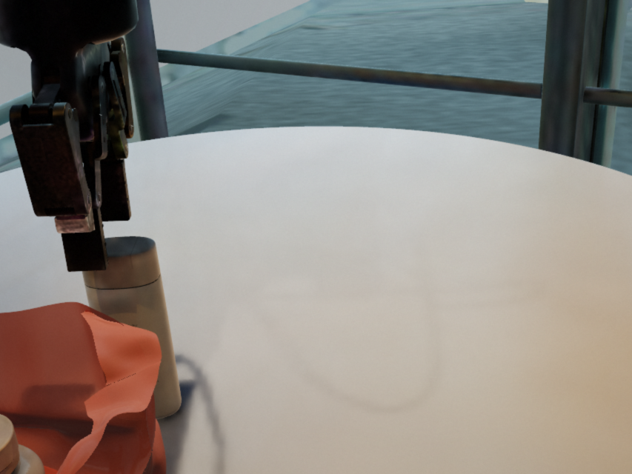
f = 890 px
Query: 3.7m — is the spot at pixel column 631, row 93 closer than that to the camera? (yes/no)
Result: yes
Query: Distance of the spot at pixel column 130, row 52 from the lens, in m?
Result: Roughly 1.778m from the viewpoint.
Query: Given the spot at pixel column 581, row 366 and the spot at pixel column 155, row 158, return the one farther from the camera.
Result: The spot at pixel column 155, row 158, it's more distant.
